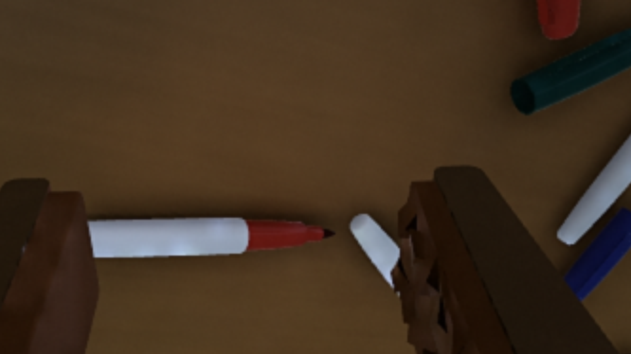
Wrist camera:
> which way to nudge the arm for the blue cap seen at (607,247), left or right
Right, as far as I can tell.
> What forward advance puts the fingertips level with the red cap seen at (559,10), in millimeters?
Looks like 176 mm.
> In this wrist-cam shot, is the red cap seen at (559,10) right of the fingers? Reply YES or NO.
YES.
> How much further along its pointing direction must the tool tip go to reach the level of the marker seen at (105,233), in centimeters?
About 12.3 cm.
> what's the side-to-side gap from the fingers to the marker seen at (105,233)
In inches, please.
For the marker seen at (105,233): 1.5 in left.
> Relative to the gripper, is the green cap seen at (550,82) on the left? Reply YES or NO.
NO.
